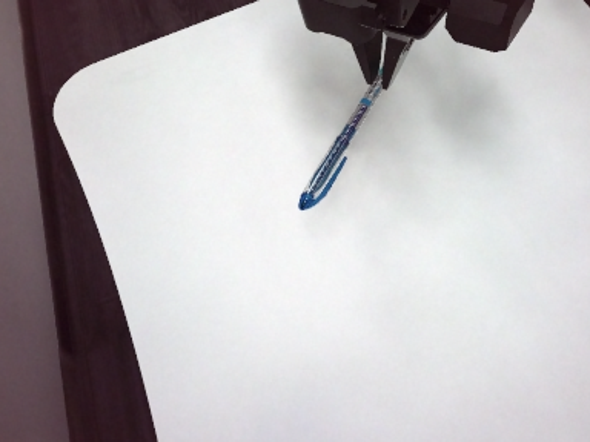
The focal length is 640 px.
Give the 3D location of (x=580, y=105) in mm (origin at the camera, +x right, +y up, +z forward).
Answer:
(220, 90, 489)

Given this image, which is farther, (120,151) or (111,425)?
(111,425)

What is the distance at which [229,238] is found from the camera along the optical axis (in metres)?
0.48

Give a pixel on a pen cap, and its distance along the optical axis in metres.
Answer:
(332, 155), 0.456 metres

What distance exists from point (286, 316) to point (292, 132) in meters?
0.16

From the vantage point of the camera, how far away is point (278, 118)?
1.752ft

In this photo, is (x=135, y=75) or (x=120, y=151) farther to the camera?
(x=135, y=75)

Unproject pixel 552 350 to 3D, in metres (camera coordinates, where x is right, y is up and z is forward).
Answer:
(0.164, -0.082, 0.403)

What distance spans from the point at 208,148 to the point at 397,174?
158mm

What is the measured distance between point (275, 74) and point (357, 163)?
121mm

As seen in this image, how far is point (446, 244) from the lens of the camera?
0.45 metres

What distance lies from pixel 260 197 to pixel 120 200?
116 mm

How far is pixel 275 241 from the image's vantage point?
18.79 inches

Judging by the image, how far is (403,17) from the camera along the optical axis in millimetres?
362

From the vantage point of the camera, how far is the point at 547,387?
393 millimetres

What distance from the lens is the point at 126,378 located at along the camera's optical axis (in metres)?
1.16

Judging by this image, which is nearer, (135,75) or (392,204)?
(392,204)

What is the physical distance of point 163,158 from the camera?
0.53 m
